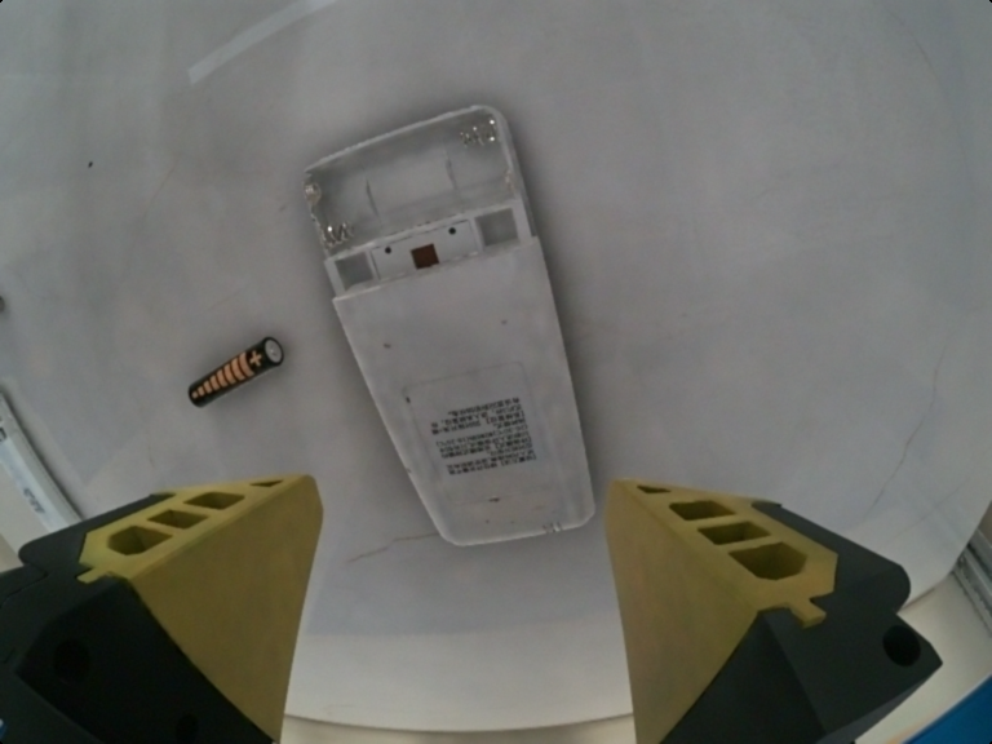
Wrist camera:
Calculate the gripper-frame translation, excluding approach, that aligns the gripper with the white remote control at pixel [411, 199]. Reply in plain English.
Slide 1.2 cm to the left and 6.7 cm up.
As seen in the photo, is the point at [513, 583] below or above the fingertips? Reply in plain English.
The point at [513, 583] appears below the fingertips in the photo.
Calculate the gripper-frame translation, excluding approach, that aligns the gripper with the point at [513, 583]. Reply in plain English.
Slide 1.7 cm to the right and 9.1 cm down.
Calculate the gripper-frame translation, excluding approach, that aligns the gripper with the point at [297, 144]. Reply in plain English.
Slide 4.6 cm to the left and 8.6 cm up.
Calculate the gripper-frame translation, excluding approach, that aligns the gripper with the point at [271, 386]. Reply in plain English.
Slide 6.8 cm to the left and 0.9 cm up.
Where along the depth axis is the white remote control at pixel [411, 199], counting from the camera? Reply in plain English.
9.9 cm.
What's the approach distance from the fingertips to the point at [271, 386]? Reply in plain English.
3.9 cm more.
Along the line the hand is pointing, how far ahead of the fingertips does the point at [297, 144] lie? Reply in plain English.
I'd say 3.3 cm.
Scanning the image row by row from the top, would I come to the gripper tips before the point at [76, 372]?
No.
